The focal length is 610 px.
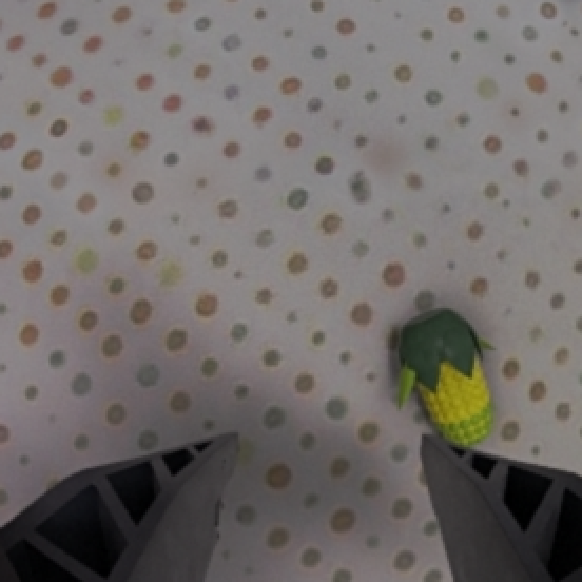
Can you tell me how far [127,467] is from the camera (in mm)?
87

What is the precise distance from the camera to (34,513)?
68 mm

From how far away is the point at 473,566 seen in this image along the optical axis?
76 mm

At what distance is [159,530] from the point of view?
0.226 feet

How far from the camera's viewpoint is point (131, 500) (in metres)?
0.087

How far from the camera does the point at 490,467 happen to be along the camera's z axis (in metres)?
0.093
